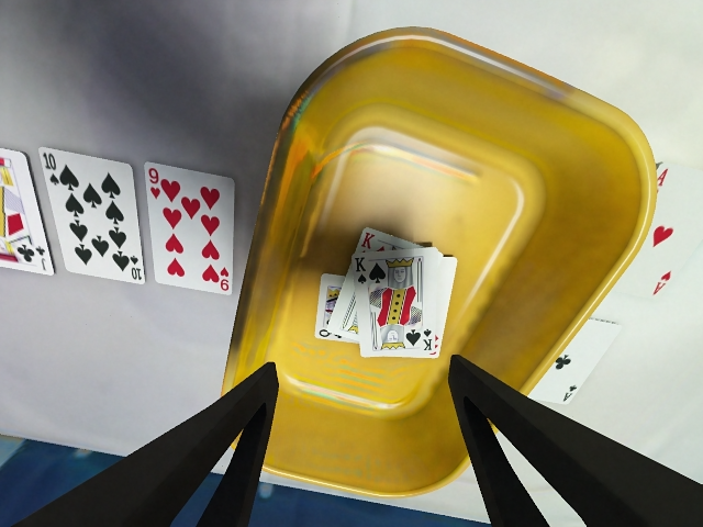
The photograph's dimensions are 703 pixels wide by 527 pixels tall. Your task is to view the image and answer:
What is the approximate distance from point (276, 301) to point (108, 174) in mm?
134

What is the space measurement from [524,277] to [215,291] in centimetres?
21.5

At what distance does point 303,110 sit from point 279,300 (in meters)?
0.126

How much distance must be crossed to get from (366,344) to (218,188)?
150 millimetres

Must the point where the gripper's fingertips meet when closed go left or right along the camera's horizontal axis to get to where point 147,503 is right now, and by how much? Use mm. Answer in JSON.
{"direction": "left", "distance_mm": 38}

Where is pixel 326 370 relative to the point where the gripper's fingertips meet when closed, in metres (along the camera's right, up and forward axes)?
(-0.025, -0.047, 0.117)

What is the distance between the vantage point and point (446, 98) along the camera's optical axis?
0.121 meters

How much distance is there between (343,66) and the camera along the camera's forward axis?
9.5 centimetres

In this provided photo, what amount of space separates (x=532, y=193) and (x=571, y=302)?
2.74 inches

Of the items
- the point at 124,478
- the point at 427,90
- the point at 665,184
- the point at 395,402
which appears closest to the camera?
the point at 124,478

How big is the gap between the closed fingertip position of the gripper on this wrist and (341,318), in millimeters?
90

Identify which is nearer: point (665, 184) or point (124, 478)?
point (124, 478)

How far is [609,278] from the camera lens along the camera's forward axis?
12.4cm

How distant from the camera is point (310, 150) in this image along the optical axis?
0.436 feet

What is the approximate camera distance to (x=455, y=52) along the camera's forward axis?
0.304 feet

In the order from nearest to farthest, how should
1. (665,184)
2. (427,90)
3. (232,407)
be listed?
1. (232,407)
2. (427,90)
3. (665,184)

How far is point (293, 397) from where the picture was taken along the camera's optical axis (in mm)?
223

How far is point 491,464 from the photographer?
79mm

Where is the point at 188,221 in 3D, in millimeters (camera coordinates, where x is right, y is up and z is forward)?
(-111, 29, 179)

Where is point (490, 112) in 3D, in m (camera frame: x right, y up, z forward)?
(0.064, 0.069, 0.121)

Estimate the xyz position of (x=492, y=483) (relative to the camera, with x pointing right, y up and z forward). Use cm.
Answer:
(4.1, -6.3, 7.6)

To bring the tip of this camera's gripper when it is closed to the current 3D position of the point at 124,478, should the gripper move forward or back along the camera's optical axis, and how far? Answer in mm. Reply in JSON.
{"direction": "back", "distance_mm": 58}

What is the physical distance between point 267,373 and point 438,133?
152 millimetres

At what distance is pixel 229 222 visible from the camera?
7.04 inches

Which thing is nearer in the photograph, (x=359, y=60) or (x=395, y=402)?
(x=359, y=60)

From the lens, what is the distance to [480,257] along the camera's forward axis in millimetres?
184

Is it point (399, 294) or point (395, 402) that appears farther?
point (395, 402)
